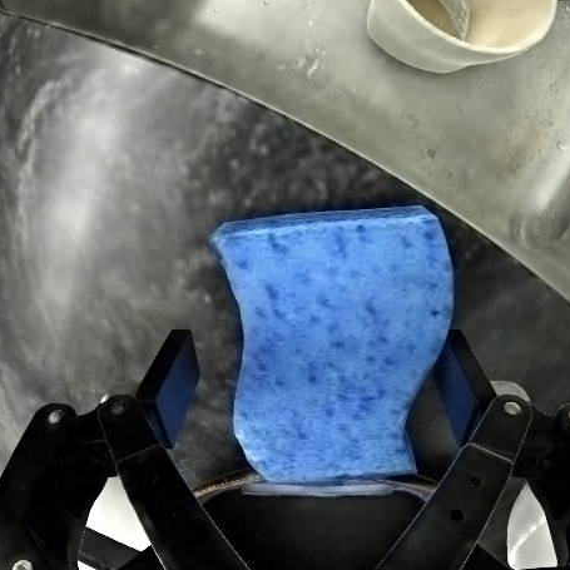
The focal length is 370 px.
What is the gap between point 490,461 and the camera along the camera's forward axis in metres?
0.059

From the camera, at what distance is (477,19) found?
7.10 inches

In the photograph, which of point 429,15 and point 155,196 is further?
point 429,15

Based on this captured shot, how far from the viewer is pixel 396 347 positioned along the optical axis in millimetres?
116

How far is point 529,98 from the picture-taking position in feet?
0.705

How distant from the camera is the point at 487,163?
0.240m

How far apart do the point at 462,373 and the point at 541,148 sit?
23.9 cm

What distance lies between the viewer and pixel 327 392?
126 millimetres

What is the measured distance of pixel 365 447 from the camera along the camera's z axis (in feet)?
0.447

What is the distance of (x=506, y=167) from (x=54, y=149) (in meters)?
0.292

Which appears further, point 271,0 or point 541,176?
point 541,176

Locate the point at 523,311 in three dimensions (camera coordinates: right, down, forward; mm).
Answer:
(102, 11, 135)

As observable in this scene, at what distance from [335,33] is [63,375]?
279 millimetres

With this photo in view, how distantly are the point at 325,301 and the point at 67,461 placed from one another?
0.090m

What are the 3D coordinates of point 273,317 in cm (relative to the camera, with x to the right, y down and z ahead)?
(-0.4, 1.0, 11.5)

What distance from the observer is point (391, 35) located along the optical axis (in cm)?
17.3

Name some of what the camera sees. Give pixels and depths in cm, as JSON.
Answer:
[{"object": "blue kitchen sponge", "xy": [328, 404], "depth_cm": 12.8}]

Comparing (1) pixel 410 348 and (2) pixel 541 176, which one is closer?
(1) pixel 410 348
